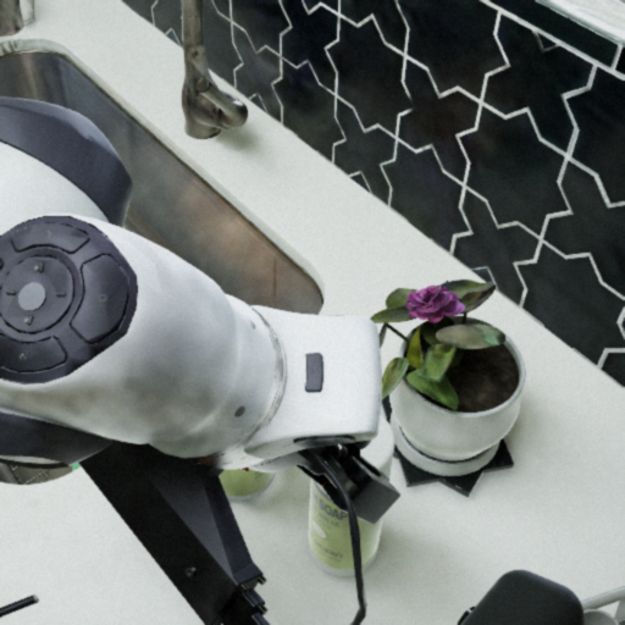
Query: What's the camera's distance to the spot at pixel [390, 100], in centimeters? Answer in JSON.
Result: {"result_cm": 92.4}
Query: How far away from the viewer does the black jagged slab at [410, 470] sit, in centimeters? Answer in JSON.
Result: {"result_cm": 77.6}
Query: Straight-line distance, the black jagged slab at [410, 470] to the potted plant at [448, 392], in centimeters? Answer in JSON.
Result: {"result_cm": 12.6}
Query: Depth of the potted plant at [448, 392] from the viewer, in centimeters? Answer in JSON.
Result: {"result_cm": 68.2}
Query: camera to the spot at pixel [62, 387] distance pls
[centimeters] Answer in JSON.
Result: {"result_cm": 31.3}
